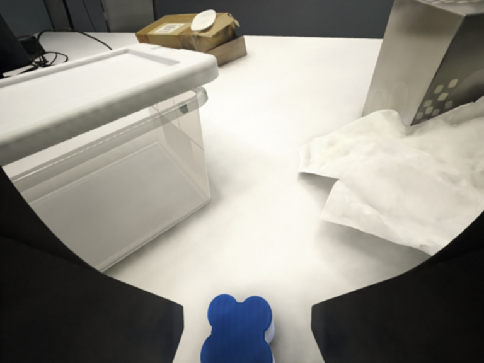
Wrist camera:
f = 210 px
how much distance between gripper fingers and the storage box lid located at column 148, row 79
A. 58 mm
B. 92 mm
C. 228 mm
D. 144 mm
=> D
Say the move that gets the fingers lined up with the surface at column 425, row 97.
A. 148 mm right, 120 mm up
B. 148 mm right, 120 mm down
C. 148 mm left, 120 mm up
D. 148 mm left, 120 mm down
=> A
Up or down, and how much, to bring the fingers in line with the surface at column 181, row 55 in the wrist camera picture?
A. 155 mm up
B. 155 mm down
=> A
